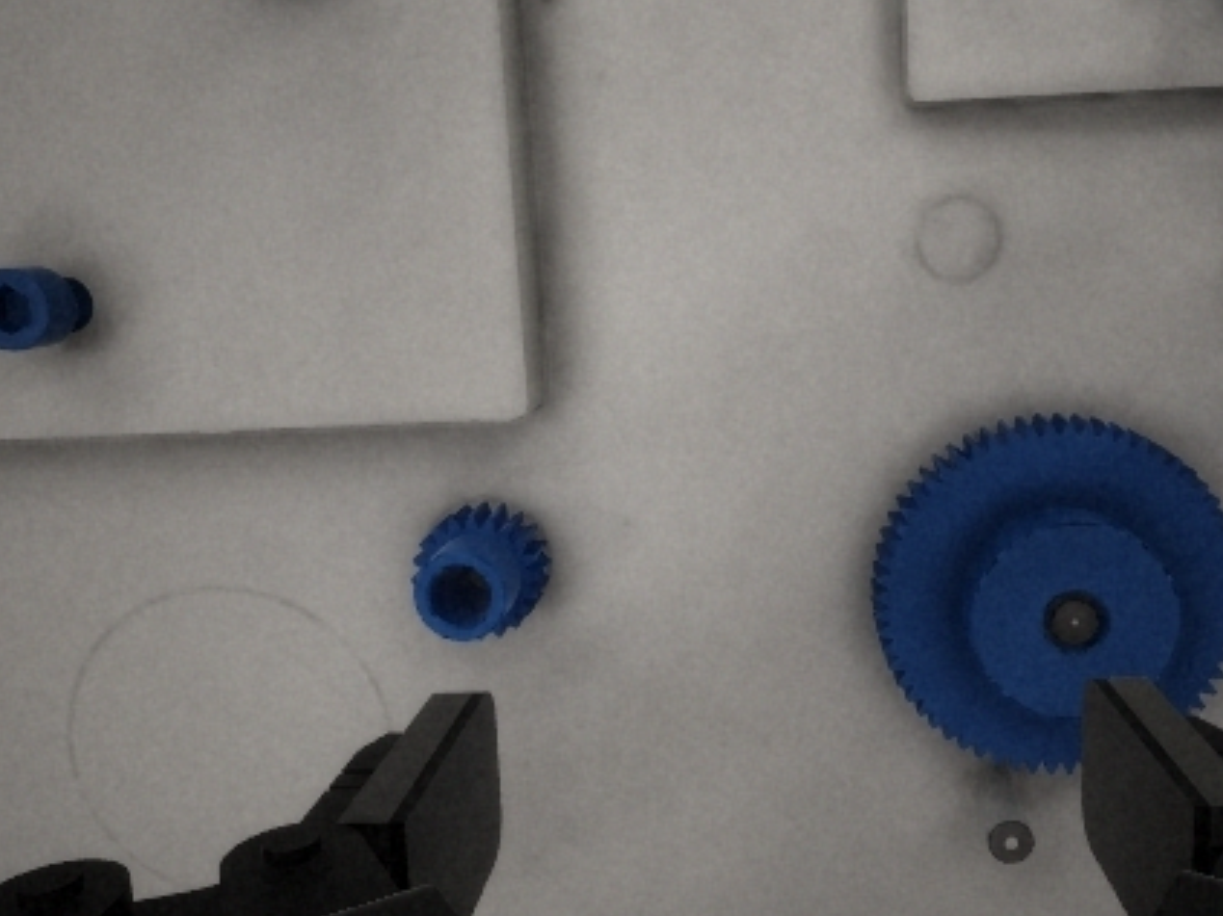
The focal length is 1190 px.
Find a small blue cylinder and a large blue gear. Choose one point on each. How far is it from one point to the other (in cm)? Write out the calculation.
Small blue cylinder: at (33, 304), depth ≈ 18.1 cm
Large blue gear: at (1010, 562), depth ≈ 19.0 cm
Offset in the image plane ≈ 15.6 cm
Depth offset = 19.0 - 18.1 = 0.9 cm
Straight-line distance = √(offset in the image plane² + depth offset²) = √(15.6² + 0.9²) = 15.6 cm
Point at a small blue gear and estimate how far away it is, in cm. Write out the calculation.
Location: (478, 614)
Edges: (433, 630), (523, 518)
Size in pixels = √((523 - 433)² + (630 - 518)²) = 144 px
Physical size ≈ 2.6 cm
Depth = focal length × physical size / size in pixels = 1190 × 2.6 / 144 = 21.5 cm
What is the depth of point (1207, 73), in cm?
18.8
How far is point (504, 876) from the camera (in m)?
0.22
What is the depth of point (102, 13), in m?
0.19
